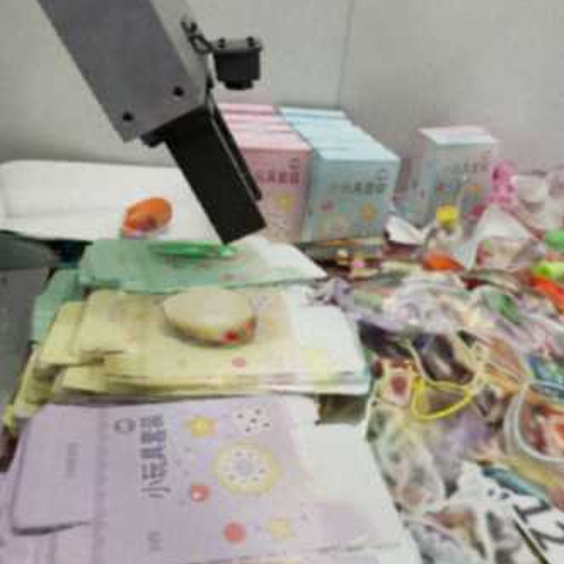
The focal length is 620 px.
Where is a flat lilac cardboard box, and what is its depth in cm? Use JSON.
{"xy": [237, 488], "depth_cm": 24.8}
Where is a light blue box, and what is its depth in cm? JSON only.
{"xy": [440, 186], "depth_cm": 56.9}
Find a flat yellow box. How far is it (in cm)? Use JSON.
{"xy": [292, 339], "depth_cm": 33.5}
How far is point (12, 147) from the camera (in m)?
0.619
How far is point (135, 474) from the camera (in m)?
0.253
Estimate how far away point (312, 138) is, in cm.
52.9
